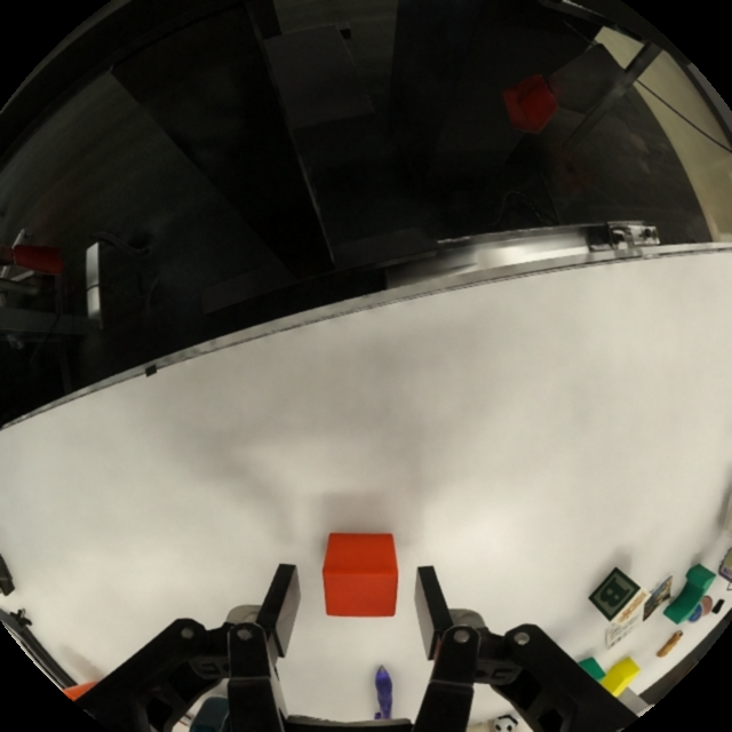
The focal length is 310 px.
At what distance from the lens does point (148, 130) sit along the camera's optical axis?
86.3cm

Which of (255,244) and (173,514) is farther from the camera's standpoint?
(255,244)

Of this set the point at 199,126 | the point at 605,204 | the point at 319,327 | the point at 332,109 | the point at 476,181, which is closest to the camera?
the point at 319,327

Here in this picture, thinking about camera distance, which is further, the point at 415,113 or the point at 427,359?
the point at 415,113

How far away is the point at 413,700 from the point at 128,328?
1.257 m

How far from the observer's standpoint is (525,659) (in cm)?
4.9

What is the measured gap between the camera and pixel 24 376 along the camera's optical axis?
902mm

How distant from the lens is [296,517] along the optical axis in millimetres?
129

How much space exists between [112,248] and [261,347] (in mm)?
1328

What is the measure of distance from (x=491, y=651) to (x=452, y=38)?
73.3 cm

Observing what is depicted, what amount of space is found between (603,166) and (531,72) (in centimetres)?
97.1

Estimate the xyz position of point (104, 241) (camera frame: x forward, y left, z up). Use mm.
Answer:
(883, 1095, 520)

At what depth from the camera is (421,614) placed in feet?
0.295

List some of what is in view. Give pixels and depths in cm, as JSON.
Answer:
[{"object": "purple pen", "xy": [386, 707], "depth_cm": 12.2}, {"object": "red cube", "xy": [364, 588], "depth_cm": 9.9}]

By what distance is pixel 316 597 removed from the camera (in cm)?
13.0

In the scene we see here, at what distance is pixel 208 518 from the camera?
129 mm

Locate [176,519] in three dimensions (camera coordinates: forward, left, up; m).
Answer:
(0.129, 0.102, -0.083)

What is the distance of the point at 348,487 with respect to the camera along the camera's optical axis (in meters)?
0.128
